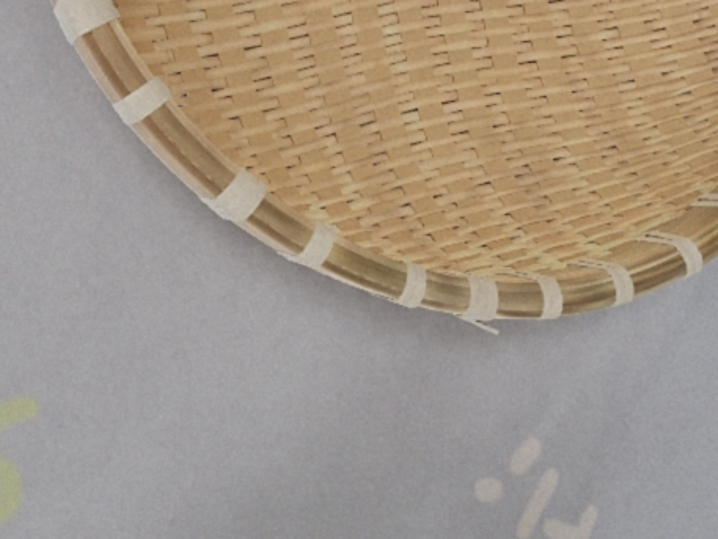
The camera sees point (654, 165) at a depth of 0.373 meters.
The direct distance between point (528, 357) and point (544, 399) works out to 0.016 meters.
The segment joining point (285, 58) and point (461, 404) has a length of 0.129 meters.
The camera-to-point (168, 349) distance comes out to 0.329 meters.
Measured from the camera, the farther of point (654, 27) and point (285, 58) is point (654, 27).
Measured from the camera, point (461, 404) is 0.377 meters away.
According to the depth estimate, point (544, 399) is 0.392 meters from the camera.
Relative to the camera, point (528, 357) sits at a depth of 0.389 meters.
